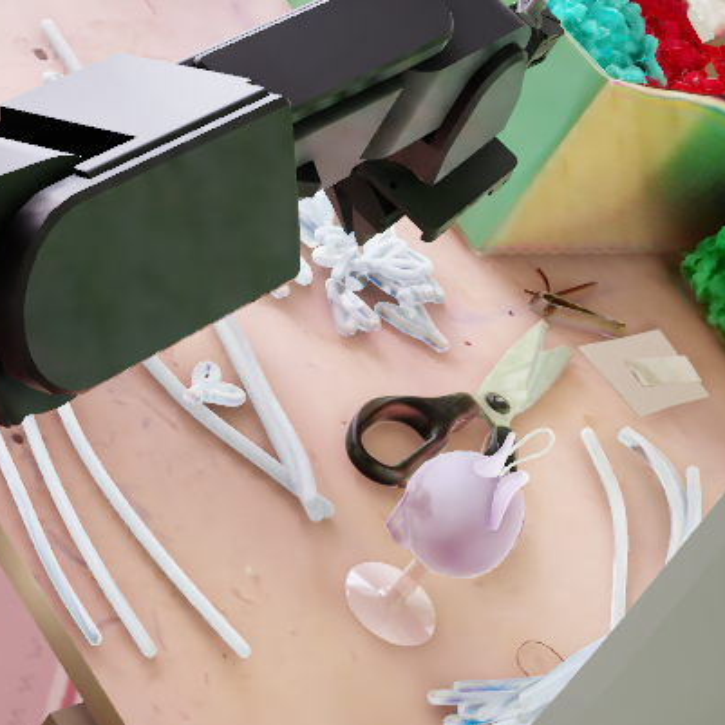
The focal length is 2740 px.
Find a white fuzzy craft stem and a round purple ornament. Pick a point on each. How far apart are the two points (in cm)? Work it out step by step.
White fuzzy craft stem: pixel (11, 480), depth ≈ 125.3 cm
Round purple ornament: pixel (438, 519), depth ≈ 126.1 cm
Difference in the image plane ≈ 19.7 cm
Depth difference = 126.1 - 125.3 = 0.8 cm
Straight-line distance = √(difference in the image plane² + depth difference²) = √(19.7² + 0.8²) = 19.7 cm
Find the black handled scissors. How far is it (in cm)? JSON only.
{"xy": [528, 366], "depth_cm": 150.3}
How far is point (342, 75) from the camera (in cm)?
115.4
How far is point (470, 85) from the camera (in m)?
1.25
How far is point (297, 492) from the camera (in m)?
1.34
